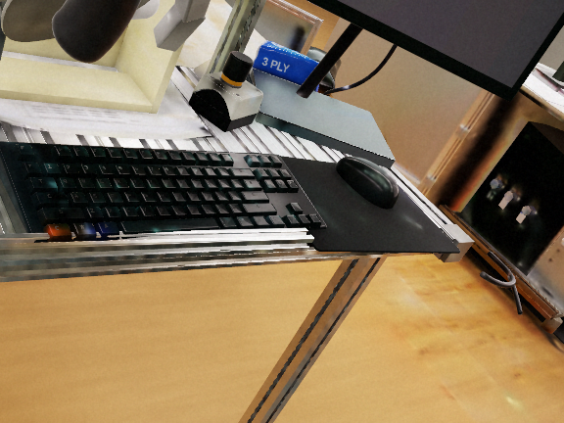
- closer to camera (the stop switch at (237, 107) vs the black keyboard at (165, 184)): black keyboard
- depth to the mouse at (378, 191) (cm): 89.0
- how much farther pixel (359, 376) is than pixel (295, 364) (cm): 70.7
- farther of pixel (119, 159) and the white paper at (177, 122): white paper at (177, 122)
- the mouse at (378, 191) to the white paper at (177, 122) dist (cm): 28.7
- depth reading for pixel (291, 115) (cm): 99.2
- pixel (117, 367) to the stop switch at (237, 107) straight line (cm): 81.3
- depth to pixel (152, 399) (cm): 140.9
